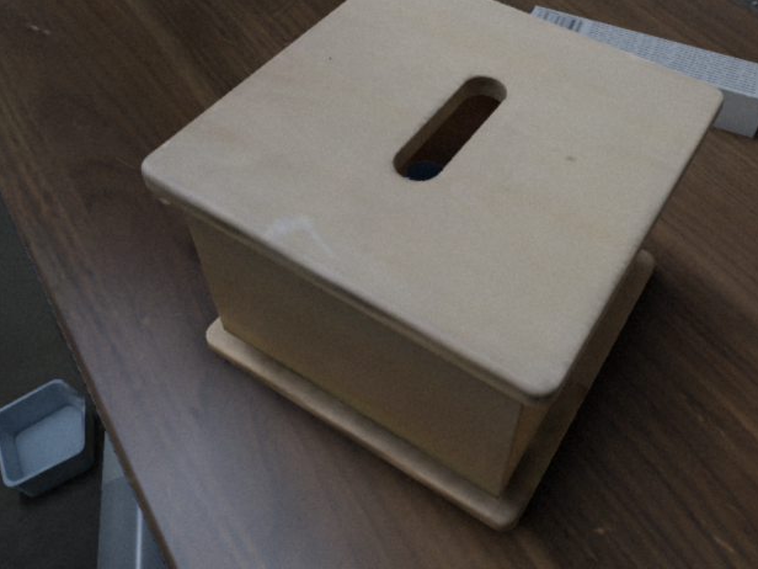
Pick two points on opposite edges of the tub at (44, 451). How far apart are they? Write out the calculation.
True size ~ 14.5 cm
Opposite edges: (21, 396), (65, 481)
Size in the image = sqrt((65 - 21)**2 + (481 - 396)**2) = 96 px
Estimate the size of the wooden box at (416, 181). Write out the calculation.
True size ~ 18.0 cm
Opposite edges: (297, 403), (510, 7)
Size in the image = sqrt((510 - 297)**2 + (403 - 7)**2) = 450 px
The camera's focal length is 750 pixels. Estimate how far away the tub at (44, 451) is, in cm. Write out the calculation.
Depth = focal length * true size / size in the image = 750 * 14.5 / 96 = 113.3 cm
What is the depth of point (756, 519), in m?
0.289
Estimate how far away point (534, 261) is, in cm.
22.3
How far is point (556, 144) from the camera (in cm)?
25.6
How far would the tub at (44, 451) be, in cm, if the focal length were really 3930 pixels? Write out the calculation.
Depth = focal length * true size / size in the image = 3930 * 14.5 / 96 = 593.6 cm
